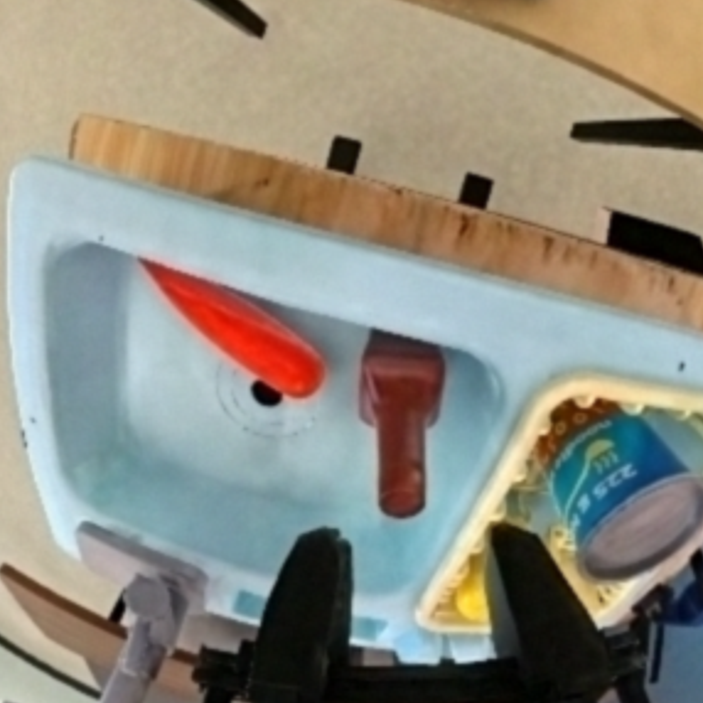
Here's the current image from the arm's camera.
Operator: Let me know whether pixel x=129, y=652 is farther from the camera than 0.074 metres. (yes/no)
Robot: yes
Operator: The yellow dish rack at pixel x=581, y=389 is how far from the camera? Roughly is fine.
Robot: 15 centimetres
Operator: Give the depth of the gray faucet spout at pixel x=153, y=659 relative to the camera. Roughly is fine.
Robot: 20 centimetres
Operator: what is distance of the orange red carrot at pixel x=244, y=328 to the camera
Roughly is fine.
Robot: 20 centimetres
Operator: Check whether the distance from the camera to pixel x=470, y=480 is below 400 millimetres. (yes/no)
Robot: yes
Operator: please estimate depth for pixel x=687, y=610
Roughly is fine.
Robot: 31 centimetres
